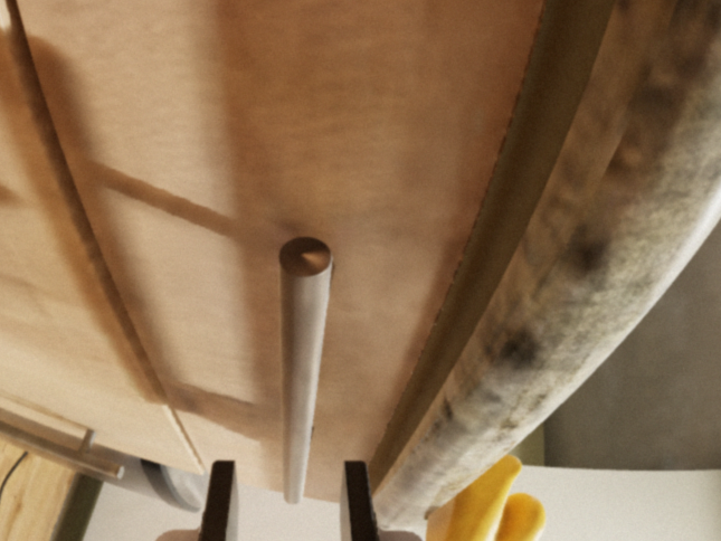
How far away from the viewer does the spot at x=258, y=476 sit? Approx. 34.1 centimeters
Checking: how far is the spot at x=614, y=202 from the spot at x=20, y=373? Approx. 33.9 centimeters
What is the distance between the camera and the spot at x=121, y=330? Approx. 19.1 centimeters
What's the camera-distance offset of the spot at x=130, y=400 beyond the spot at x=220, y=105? Approx. 15.4 centimeters
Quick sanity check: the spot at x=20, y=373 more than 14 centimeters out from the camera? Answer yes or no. Yes
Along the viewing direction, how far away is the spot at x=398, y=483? Approx. 21.9 centimeters
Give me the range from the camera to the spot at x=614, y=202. Approx. 7.7 centimeters
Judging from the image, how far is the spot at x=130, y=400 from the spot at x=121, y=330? Approx. 8.9 centimeters
